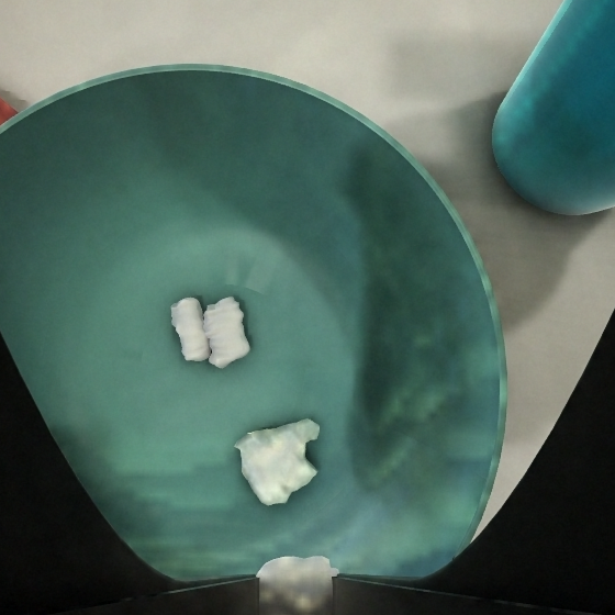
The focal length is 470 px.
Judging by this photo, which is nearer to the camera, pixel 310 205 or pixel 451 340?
pixel 451 340

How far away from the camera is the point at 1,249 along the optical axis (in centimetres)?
15.3

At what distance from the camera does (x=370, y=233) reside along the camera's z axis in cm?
16.8

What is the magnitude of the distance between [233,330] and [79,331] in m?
0.060

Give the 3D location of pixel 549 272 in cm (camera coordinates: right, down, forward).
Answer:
(9.9, -1.4, 19.8)

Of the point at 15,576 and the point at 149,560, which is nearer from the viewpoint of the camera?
the point at 15,576

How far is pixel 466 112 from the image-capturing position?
204 millimetres

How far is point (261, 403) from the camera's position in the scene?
18.7 cm

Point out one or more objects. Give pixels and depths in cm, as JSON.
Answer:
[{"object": "white foam scrap", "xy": [290, 470], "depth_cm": 17.3}]

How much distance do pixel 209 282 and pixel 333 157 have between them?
0.072 m

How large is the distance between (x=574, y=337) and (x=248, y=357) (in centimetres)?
13.2

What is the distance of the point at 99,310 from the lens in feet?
0.604

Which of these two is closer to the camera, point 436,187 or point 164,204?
point 436,187

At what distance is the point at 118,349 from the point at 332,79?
144mm

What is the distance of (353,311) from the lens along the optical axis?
0.185 metres

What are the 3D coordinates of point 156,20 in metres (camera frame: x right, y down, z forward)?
(-0.066, -0.125, 0.205)

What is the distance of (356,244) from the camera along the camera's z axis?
0.176 metres

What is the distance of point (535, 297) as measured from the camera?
19.7cm
